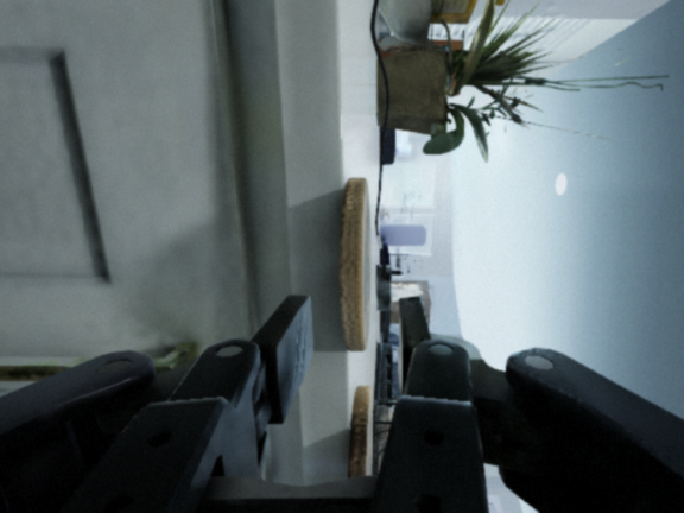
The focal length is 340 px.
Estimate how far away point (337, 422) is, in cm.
20.8
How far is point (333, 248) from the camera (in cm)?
18.3
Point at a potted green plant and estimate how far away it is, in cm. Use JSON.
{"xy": [429, 78], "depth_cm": 70.4}
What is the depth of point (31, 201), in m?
0.196
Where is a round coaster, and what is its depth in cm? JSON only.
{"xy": [360, 259], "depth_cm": 15.7}
